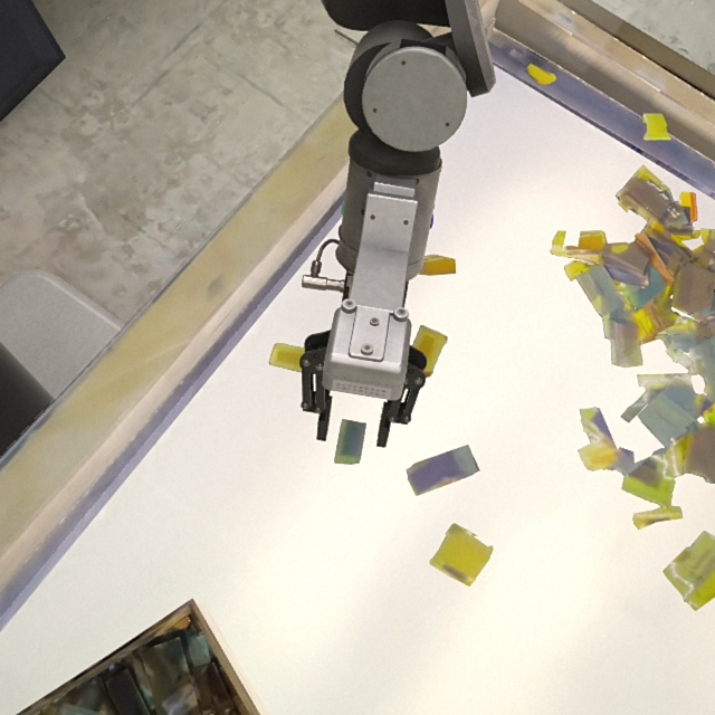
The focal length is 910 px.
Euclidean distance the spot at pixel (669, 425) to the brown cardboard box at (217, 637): 39.1 centimetres.
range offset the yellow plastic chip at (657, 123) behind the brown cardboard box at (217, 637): 22.2 centimetres.
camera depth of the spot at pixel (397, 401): 66.2 centimetres.
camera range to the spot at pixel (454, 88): 49.7 centimetres.
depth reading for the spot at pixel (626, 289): 77.5 centimetres.
